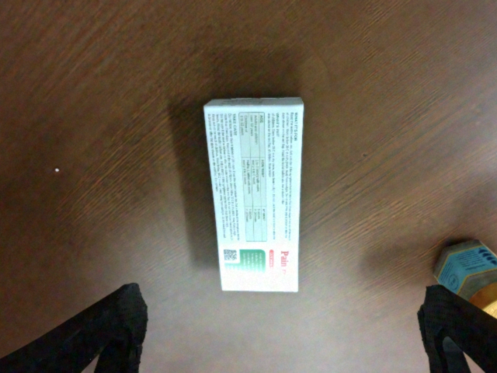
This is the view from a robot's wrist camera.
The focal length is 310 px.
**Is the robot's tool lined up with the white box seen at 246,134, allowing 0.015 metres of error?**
Nope.

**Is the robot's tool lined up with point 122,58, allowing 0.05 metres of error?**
Nope.

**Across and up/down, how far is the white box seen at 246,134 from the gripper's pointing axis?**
Left by 2 centimetres, up by 2 centimetres.

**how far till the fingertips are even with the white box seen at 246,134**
9 centimetres.

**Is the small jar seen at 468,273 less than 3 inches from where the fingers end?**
Nope.

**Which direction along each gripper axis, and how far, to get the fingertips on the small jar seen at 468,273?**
Right by 11 centimetres, down by 6 centimetres, forward by 8 centimetres.

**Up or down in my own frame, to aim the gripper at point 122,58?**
Up.

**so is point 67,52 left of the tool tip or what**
Yep.

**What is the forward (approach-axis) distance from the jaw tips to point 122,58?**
11 centimetres.

